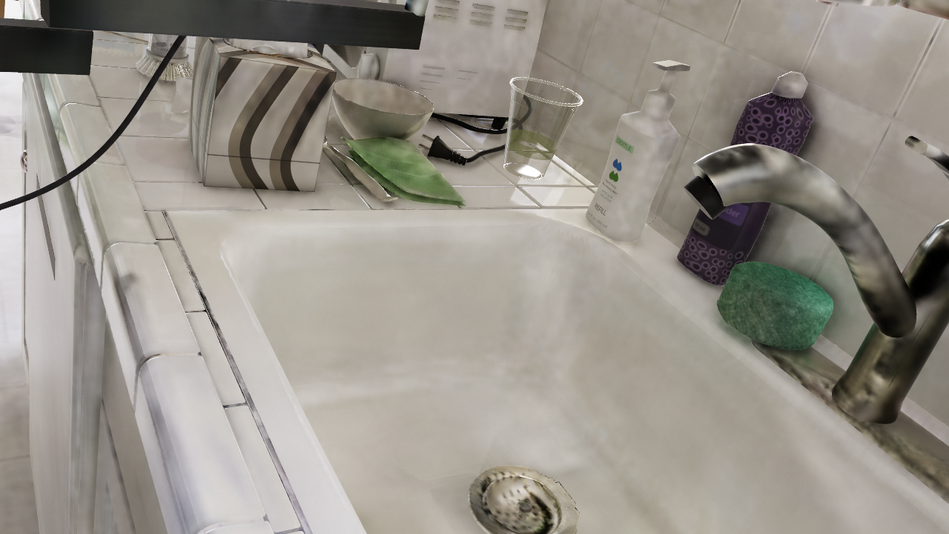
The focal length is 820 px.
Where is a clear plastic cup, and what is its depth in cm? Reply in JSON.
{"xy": [536, 109], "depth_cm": 98.1}
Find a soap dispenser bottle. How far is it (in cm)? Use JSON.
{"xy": [629, 199], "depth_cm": 90.9}
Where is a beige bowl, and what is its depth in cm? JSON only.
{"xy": [406, 110], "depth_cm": 104.8}
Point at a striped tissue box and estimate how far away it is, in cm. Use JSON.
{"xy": [259, 142], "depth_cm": 79.7}
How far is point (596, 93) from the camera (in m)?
1.09
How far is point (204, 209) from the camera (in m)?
0.76
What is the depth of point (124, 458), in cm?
70.6
